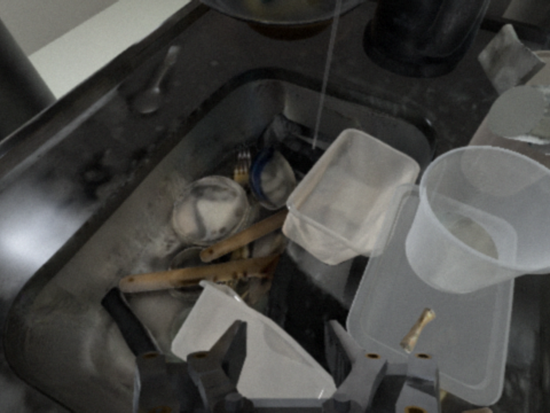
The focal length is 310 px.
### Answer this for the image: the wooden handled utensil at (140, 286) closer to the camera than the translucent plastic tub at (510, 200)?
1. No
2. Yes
1

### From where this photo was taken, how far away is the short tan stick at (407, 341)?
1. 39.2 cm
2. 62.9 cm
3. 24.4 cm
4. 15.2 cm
3

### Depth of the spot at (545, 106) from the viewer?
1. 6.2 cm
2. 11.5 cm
2

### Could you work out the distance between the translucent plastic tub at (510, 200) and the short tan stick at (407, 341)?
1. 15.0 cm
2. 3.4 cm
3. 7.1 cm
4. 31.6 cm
1

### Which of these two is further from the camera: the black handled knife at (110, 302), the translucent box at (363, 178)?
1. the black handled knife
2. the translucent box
2

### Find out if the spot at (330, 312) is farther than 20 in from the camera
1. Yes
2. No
2

